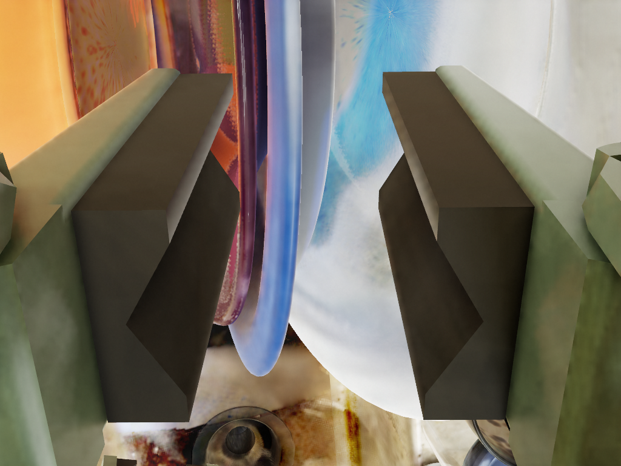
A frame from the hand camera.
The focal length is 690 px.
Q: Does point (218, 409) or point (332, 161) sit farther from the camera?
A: Point (218, 409)
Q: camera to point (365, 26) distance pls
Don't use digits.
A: Twenty-three centimetres
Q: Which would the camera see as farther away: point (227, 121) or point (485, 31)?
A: Point (227, 121)
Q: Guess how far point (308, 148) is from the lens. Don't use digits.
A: Fifteen centimetres
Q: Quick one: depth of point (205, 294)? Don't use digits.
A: Eight centimetres
